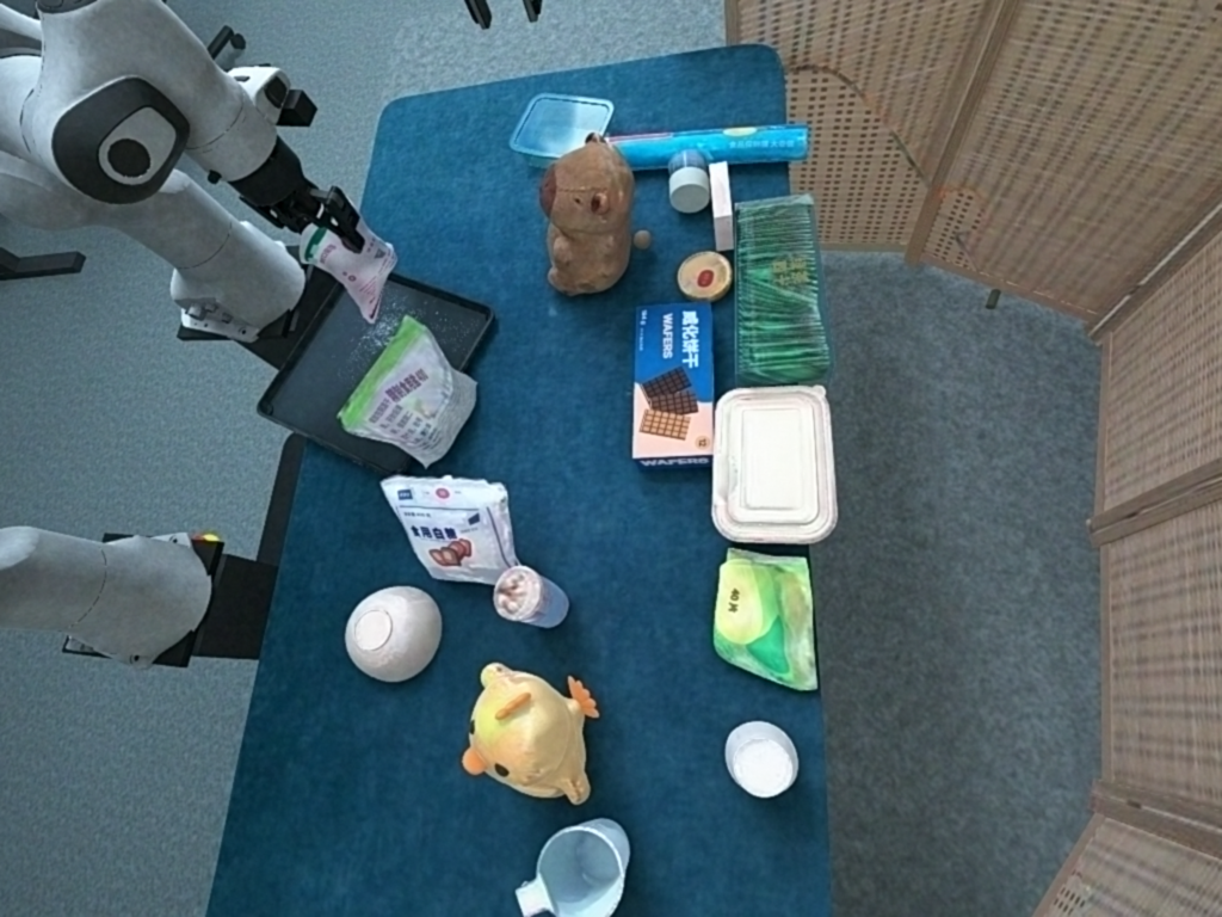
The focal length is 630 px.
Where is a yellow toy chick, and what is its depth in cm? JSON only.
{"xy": [535, 743], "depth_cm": 55.1}
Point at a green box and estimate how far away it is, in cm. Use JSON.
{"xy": [791, 345], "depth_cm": 73.9}
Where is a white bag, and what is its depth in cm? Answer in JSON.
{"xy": [473, 539], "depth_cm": 71.1}
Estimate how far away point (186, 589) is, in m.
0.844
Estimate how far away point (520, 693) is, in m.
0.566
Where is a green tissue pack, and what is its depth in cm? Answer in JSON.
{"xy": [747, 620], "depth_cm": 68.2}
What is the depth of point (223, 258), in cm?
90.5
